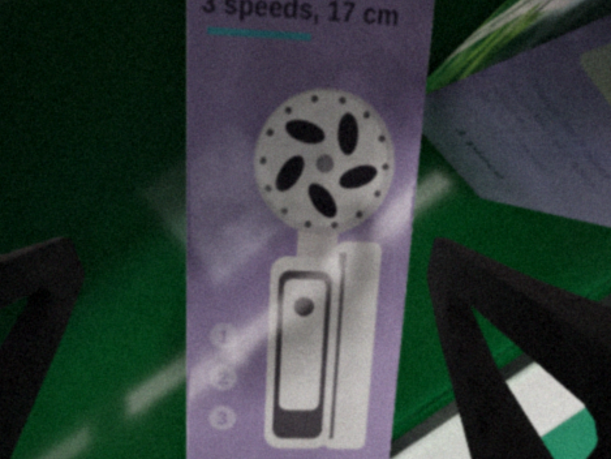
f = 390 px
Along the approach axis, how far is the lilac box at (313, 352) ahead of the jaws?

0.7 centimetres

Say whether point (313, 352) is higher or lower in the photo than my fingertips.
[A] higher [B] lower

[B]

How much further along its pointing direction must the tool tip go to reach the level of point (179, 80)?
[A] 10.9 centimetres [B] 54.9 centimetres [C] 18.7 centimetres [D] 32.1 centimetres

[A]

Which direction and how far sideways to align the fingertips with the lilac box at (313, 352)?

right 1.7 centimetres

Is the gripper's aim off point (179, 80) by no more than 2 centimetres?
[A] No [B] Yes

[A]

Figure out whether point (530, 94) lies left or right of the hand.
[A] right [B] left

[A]

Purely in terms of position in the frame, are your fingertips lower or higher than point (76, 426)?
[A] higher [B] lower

[A]

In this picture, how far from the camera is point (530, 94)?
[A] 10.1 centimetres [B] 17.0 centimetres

[A]

